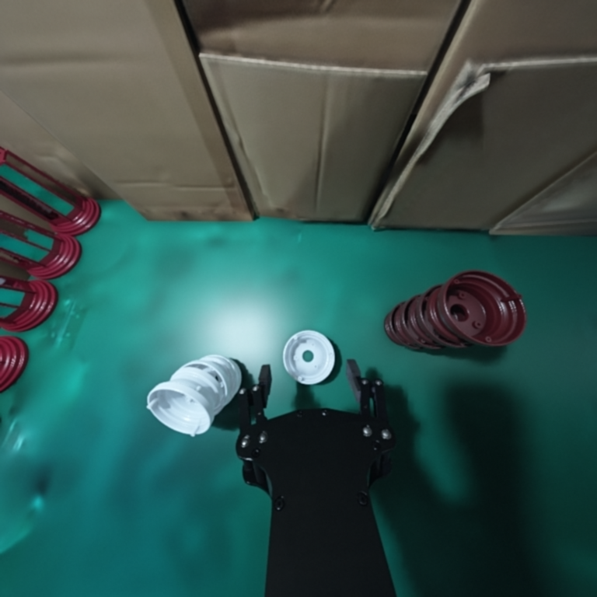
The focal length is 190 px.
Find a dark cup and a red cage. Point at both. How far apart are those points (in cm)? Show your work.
Dark cup: at (497, 310), depth ≈ 15.4 cm
Red cage: at (20, 297), depth ≈ 24.4 cm
Gap across the image ≈ 52.5 cm
Depth gap = 24.4 − 15.4 = 9.0 cm
Straight-line distance = √(gap across the image² + depth gap²) = √(52.5² + 9.0²) = 53.3 cm
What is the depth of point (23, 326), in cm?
25.4
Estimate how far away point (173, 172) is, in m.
0.229
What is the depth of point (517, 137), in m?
0.172
